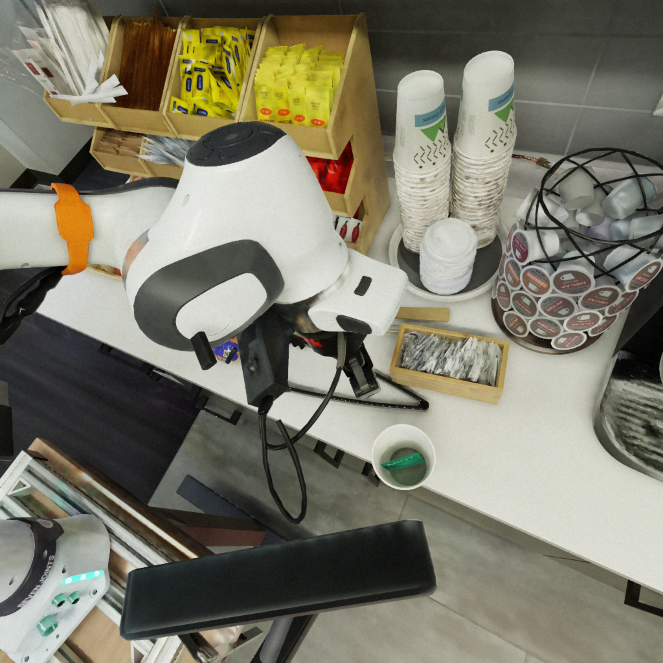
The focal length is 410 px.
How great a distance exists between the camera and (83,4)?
2.315 ft

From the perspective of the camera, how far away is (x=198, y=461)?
1.662 meters

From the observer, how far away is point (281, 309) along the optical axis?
36.7cm

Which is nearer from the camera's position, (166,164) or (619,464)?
(619,464)

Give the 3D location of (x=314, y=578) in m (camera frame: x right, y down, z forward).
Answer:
(-0.009, 0.126, 0.208)

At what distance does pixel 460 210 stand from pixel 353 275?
0.446m

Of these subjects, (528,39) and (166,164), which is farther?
(166,164)

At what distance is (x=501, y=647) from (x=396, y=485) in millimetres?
1051

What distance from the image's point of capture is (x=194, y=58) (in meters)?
0.692

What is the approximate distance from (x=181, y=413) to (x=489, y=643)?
4.536ft

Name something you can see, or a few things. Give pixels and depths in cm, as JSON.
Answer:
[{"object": "mustard sachets", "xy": [281, 65], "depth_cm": 62.9}, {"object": "coffee pod", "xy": [520, 239], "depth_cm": 54.6}]

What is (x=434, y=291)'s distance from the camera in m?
0.768

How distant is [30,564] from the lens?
0.583 m

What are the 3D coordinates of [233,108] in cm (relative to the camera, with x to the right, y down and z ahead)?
(-17.0, -38.7, 70.7)

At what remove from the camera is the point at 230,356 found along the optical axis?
426 millimetres

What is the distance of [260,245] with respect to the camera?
0.294 metres

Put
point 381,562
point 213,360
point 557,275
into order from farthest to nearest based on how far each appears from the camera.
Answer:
point 557,275 → point 213,360 → point 381,562

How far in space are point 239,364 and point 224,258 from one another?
1.824 feet
